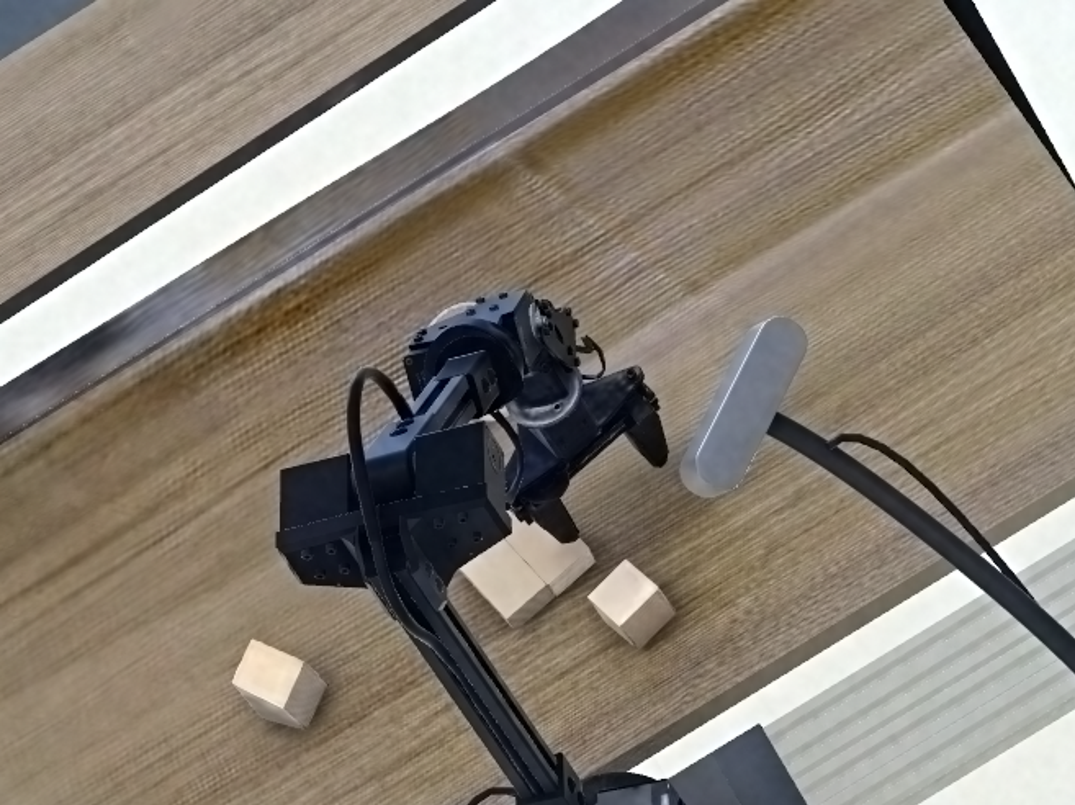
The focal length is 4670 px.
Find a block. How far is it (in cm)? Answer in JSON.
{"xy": [634, 617], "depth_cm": 251.1}
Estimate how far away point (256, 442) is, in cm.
268.0
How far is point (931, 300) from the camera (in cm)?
257.7
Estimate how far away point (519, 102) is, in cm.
271.9
